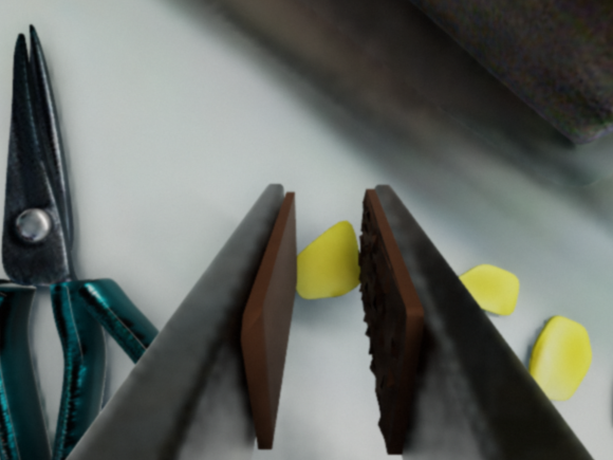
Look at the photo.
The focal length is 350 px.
Question: Report the depth value at the small yellow scrap at 565,367. In millimetres, please. Just the number.
Answer: 102

Question: Camera distance of the green handled scissors at 31,152? In millimetres, please. Just the number.
Answer: 110

Question: Is pixel 403,218 farther from the camera than pixel 521,44? Return a boolean.
Answer: false

Question: Report the depth value at pixel 494,425. In millimetres, please. Just the number.
Answer: 25

Question: Distance of pixel 514,91 from the lens? In millimetres, please. Just the number.
Answer: 109

